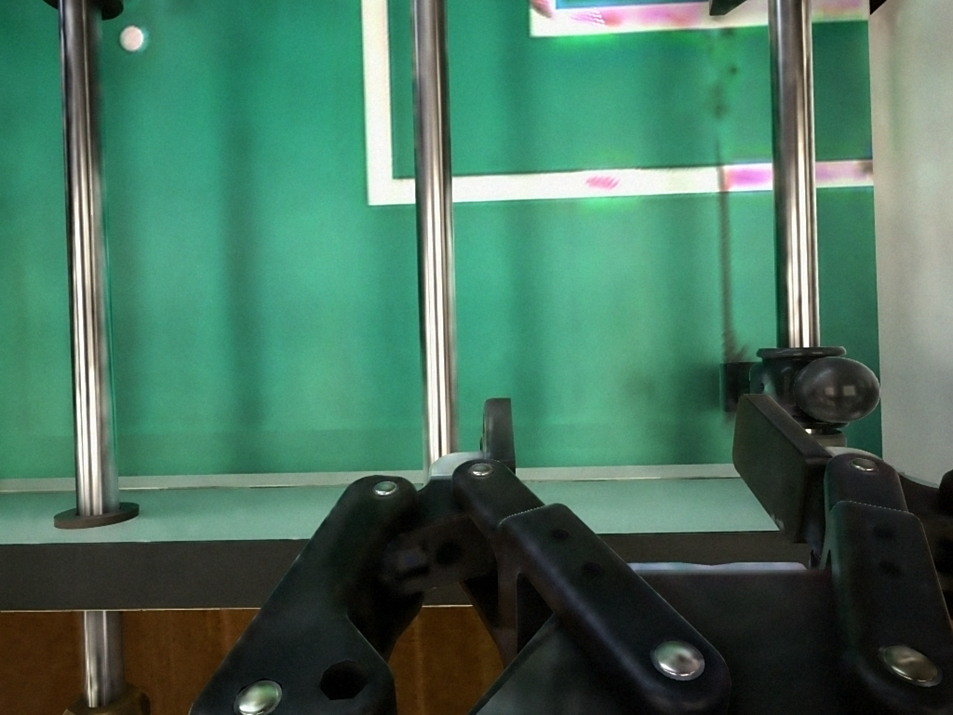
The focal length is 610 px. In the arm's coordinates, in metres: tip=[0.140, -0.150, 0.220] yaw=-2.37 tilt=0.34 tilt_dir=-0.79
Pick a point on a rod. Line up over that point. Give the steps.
Rod: at (79, 147)
Going straight down, the gripper lands at: (561, 388)
Error right in the image ≈ -0.207 m
Error up in the image ≈ 0.109 m
Image right, in the arm's axes = (cos(yaw), sin(yaw)) = (cos(-2.37), sin(-2.37)) = (-0.717, -0.697)
Image up, in the arm's axes = (-sin(yaw), cos(yaw)) = (0.697, -0.717)
Move = error right × image right + error up × image up = -0.207 × (-0.717, -0.697) + 0.109 × (0.697, -0.717) = (0.224, 0.066) m
Target = tip + move = (0.140, -0.150) + (0.224, 0.066) = (0.364, -0.084) m
Distance to move = √(0.224² + 0.066²) = 0.234 m
Lined up before the move (within 0.02 m)? 0.234 ≥ 0.02, so no
